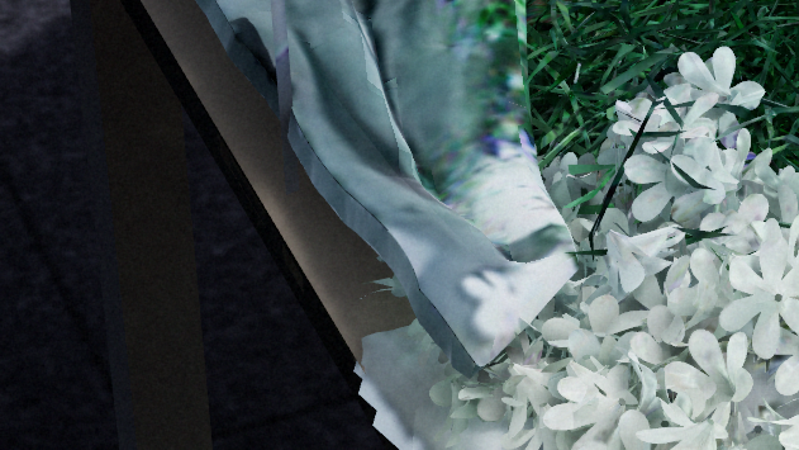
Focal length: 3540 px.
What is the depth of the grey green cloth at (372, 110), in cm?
115.6
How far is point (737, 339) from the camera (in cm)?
99.9
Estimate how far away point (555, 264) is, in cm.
104.3
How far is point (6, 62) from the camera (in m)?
2.574
